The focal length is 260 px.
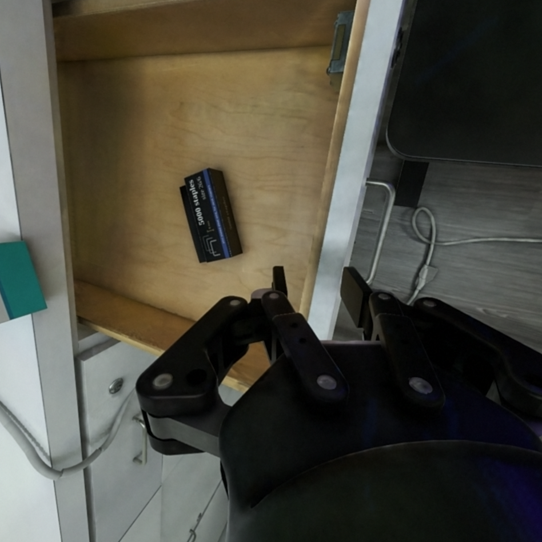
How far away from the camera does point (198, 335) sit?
9.5cm

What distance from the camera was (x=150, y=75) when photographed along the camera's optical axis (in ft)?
1.088

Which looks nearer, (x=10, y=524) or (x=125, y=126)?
(x=125, y=126)

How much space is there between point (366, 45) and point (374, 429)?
0.209 meters

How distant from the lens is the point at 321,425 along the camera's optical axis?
0.067 meters

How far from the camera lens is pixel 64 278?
298 mm

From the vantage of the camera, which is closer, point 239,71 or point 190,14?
point 190,14

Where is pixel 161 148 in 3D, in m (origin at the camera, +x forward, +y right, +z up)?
(0.351, -0.152, 0.171)

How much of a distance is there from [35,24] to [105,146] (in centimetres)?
17.0

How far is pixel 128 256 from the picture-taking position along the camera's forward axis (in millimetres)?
421

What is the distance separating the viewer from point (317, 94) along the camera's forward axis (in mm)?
269

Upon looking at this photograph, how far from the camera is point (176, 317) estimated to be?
1.318 ft

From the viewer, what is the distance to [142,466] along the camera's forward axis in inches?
20.85

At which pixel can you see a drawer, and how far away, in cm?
[146, 534], 60.4 cm

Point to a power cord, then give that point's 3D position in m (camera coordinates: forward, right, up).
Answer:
(426, 273), at (0.888, 0.530, -0.007)

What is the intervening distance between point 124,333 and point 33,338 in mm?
91

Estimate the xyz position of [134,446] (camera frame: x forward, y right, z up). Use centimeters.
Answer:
(49.1, -26.1, -33.4)

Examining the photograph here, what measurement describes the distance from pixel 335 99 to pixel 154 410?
307 mm

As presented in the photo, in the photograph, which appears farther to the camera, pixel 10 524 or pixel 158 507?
pixel 158 507
